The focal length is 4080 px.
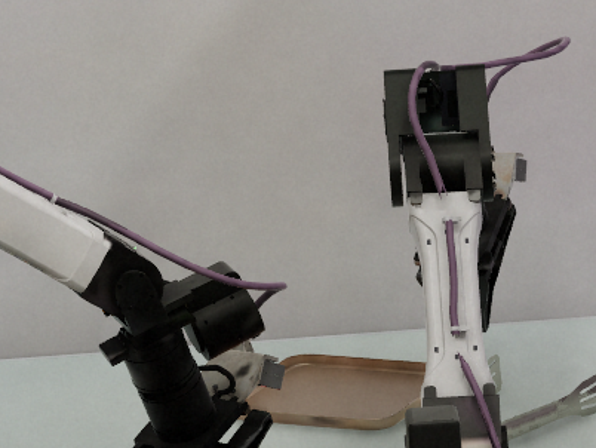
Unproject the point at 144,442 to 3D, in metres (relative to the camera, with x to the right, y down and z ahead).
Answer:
(-0.135, 0.192, 3.590)

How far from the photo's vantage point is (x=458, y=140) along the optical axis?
358.5cm

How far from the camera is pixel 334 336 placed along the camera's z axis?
4277mm

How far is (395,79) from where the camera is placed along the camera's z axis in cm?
361.0

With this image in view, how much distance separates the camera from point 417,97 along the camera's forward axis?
360.1cm

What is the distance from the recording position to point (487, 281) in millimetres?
3926

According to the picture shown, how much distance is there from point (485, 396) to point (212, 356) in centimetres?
24.6

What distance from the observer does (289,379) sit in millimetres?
4137

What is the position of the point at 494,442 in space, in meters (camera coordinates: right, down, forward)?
(0.166, 0.185, 3.452)

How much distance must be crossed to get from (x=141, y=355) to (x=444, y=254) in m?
0.276

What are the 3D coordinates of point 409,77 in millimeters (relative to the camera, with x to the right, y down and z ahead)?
(99, -129, 3610)

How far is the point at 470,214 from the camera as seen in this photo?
11.667 feet

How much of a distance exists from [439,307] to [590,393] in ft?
1.543

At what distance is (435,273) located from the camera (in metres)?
3.535

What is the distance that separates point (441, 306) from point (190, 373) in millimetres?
226

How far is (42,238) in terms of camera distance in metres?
3.467
